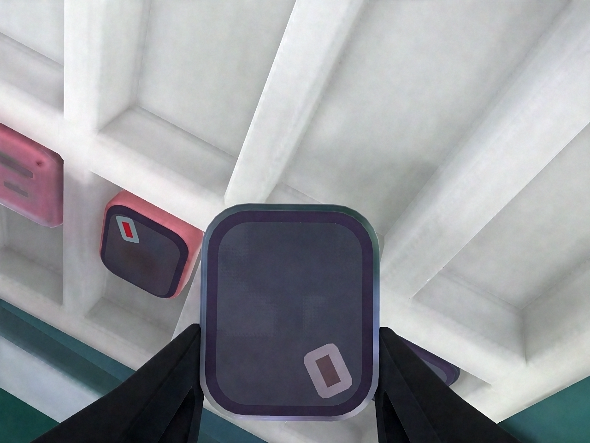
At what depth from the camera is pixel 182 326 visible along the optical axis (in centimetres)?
22.1

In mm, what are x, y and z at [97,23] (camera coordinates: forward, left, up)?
(133, 56, 56)

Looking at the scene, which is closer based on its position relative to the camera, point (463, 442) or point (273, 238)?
point (463, 442)

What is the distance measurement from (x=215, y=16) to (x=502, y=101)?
0.088 metres

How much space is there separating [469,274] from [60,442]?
14.8 cm

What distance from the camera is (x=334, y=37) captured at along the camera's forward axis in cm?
11.5

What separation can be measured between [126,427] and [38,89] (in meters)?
0.139

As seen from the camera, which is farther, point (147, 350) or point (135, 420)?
point (147, 350)

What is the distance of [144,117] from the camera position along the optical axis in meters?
0.175

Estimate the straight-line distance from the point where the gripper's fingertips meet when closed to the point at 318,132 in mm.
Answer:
75

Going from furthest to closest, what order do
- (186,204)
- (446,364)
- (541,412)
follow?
(541,412)
(446,364)
(186,204)

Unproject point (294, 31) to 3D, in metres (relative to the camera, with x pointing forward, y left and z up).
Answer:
(0.115, 0.000, 0.047)

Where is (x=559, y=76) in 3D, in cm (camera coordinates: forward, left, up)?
(10.4, -5.9, 3.2)

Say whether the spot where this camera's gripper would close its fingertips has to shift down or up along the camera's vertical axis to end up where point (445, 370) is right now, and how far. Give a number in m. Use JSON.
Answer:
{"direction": "down", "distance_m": 0.029}

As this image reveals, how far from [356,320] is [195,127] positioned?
0.102 m

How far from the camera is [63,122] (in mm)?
162

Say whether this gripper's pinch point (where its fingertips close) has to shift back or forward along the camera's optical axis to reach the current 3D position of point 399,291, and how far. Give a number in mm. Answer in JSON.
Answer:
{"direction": "forward", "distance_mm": 45}

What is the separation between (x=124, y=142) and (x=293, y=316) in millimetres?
95

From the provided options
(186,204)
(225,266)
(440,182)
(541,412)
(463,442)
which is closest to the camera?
(463,442)

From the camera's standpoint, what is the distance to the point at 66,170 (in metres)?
0.177

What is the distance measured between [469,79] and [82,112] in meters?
0.122

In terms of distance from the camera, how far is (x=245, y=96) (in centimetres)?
15.9

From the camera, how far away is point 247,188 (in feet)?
0.502

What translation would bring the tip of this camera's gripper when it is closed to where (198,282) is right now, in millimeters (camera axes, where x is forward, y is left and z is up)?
(79, 39, 5)

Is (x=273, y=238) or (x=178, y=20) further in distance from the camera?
(x=178, y=20)

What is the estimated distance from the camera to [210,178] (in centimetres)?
16.6

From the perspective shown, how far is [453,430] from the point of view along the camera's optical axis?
0.222 ft
